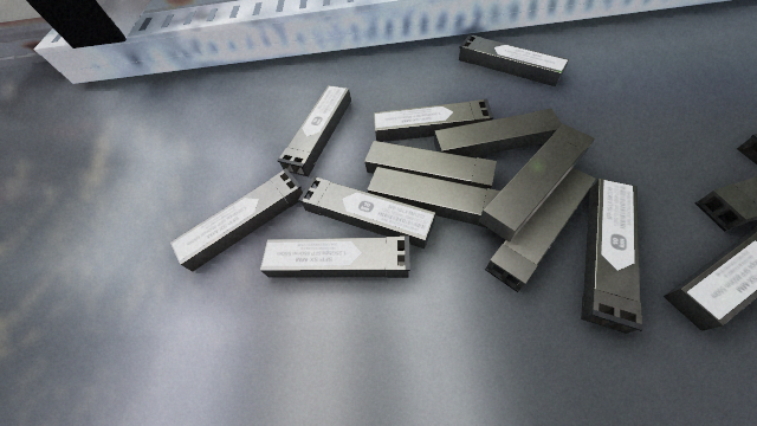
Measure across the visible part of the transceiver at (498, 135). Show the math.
True size ≈ 1.5 cm
Edge pixels: (495, 119), (501, 151)
Size in the image = sqrt((501 - 495)^2 + (151 - 119)^2) = 33 px
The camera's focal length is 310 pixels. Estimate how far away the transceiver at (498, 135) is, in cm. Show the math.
Depth = focal length * true size / size in the image = 310 * 1.5 / 33 = 14.1 cm
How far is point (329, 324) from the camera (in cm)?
11.4
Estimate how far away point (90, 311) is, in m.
0.13
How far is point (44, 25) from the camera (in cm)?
22.4
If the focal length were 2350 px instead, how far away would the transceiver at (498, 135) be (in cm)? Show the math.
Depth = focal length * true size / size in the image = 2350 * 1.5 / 33 = 106.8 cm
